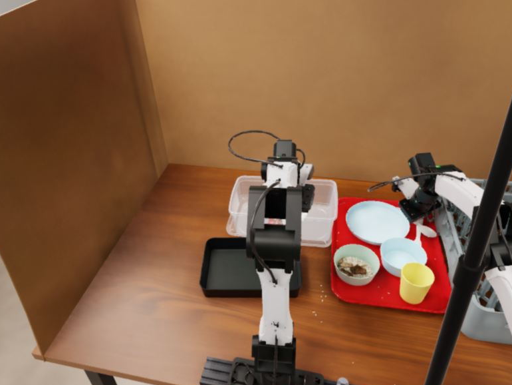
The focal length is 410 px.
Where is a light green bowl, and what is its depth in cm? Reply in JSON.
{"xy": [355, 252], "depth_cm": 115.8}
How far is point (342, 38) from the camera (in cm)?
119.7
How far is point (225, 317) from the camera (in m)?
1.05
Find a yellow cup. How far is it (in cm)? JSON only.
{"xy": [417, 280], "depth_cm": 106.2}
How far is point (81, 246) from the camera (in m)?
1.10
